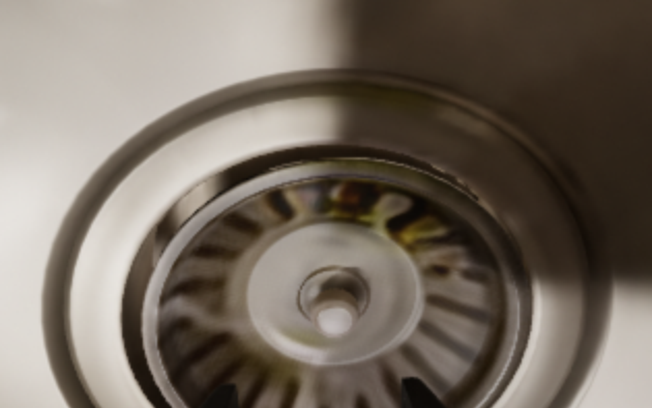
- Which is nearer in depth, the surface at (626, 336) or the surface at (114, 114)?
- the surface at (114, 114)
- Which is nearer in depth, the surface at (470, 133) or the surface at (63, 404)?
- the surface at (470, 133)
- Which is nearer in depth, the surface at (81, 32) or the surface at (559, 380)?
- the surface at (81, 32)
